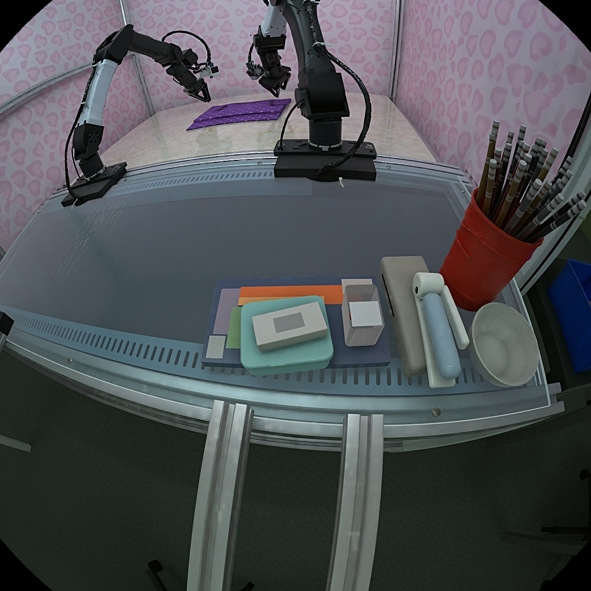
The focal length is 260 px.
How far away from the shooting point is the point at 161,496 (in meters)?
0.717

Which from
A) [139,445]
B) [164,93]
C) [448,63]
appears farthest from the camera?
[164,93]

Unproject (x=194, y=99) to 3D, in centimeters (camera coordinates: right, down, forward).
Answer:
(-50.2, -97.1, 98.6)

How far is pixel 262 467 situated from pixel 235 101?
4.716ft

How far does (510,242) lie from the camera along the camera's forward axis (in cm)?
17.3

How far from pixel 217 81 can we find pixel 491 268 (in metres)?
1.332

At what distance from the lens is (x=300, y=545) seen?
620mm

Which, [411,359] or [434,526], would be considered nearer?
[411,359]

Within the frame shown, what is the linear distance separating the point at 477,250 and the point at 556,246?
0.603 ft

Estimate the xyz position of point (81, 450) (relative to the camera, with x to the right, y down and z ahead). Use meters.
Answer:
(-0.994, 0.722, 0.784)

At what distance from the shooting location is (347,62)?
80.8 centimetres

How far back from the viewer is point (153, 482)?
0.746 m

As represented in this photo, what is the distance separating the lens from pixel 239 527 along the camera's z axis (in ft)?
2.177

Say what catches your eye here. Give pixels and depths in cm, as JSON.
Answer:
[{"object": "small white box", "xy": [268, 337], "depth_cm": 20.7}, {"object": "pencils", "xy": [548, 197], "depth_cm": 14.1}, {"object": "white bowl", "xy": [503, 362], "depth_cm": 22.1}]

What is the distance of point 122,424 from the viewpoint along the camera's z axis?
87.9 cm

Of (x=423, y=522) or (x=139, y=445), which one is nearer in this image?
(x=423, y=522)

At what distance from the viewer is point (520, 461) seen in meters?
0.669

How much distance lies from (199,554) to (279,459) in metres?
0.798
